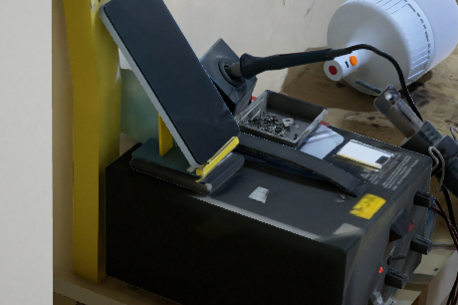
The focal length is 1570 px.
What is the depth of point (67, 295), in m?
1.569
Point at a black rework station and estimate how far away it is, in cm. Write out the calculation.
Position in the image: (197, 263)
Endpoints: (105, 218), (426, 218)
Size in pixels = 426 - 105 = 321 px
Physical size ≈ 31.2 cm
Distance from the camera = focal length * physical size / size in pixels = 1570 * 31.2 / 321 = 152.6 cm
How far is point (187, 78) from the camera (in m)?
1.476
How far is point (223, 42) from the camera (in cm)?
158.2
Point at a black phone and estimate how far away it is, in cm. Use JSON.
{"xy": [185, 106], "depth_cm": 146.0}
